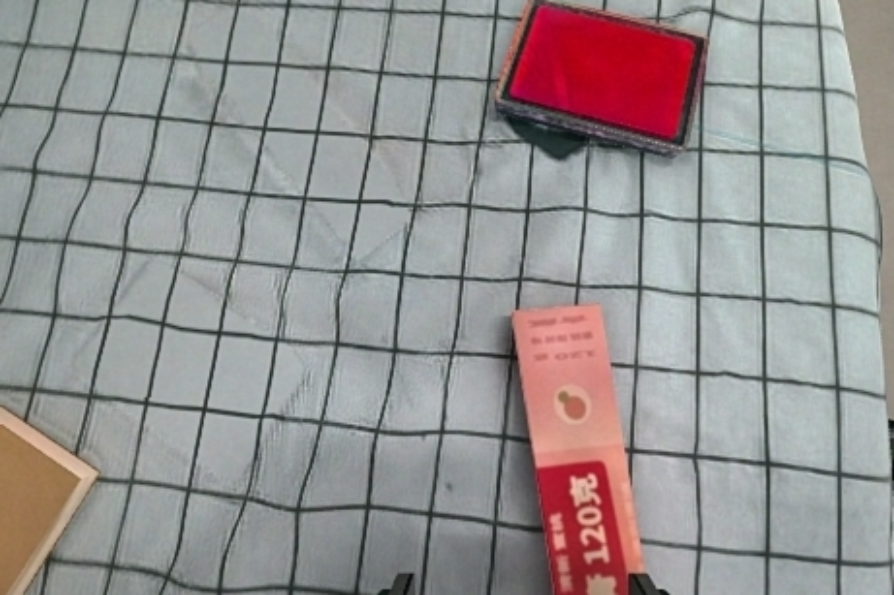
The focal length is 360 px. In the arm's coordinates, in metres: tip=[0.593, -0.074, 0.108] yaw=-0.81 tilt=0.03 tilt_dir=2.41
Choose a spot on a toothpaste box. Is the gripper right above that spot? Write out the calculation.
Toothpaste box: at (592, 483)
Where the gripper would land: (517, 513)
Offset right in the picture ≈ 0.037 m
Offset up in the picture ≈ 0.030 m
Picture right, in the arm's axes = (cos(yaw), sin(yaw)) = (cos(-0.81), sin(-0.81)) = (0.689, -0.724)
Picture up, in the arm's axes = (-sin(yaw), cos(yaw)) = (0.724, 0.689)
Move = offset right × picture right + offset up × picture up = 0.037 × (0.689, -0.724) + 0.030 × (0.724, 0.689) = (0.047, -0.006) m
New position = tip + move = (0.593, -0.074) + (0.047, -0.006) = (0.640, -0.080) m
Distance to move = √(0.047² + (-0.006)²) = 0.047 m
Lined up (within 0.02 m)? 0.047 ≥ 0.02, so no
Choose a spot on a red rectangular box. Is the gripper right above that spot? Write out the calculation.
Red rectangular box: at (582, 82)
Where the gripper would land: (517, 513)
Offset right in the picture ≈ 0.044 m
Offset up in the picture ≈ 0.268 m
Picture right, in the arm's axes = (cos(yaw), sin(yaw)) = (cos(-0.81), sin(-0.81)) = (0.689, -0.724)
Picture up, in the arm's axes = (-sin(yaw), cos(yaw)) = (0.724, 0.689)
Move = offset right × picture right + offset up × picture up = 0.044 × (0.689, -0.724) + 0.268 × (0.724, 0.689) = (0.224, 0.153) m
New position = tip + move = (0.593, -0.074) + (0.224, 0.153) = (0.817, 0.079) m
Distance to move = √(0.224² + 0.153²) = 0.271 m
Lined up (within 0.02 m)? 0.271 ≥ 0.02, so no
